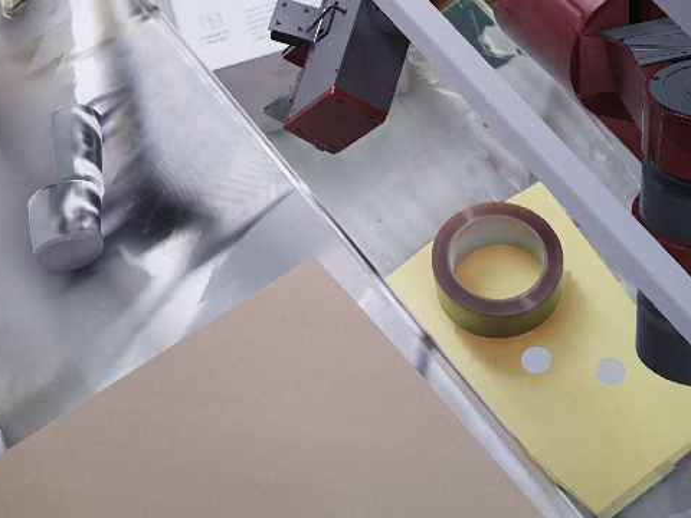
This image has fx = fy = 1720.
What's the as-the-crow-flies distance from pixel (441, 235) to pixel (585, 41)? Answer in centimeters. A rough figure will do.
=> Approximately 64 cm.
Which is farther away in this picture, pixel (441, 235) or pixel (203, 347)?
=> Pixel (441, 235) is further.
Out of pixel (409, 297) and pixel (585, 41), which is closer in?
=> The nearer one is pixel (585, 41).
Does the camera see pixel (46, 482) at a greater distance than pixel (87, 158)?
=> no
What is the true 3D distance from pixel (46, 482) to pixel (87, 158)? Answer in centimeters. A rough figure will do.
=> Roughly 30 cm in a straight line.
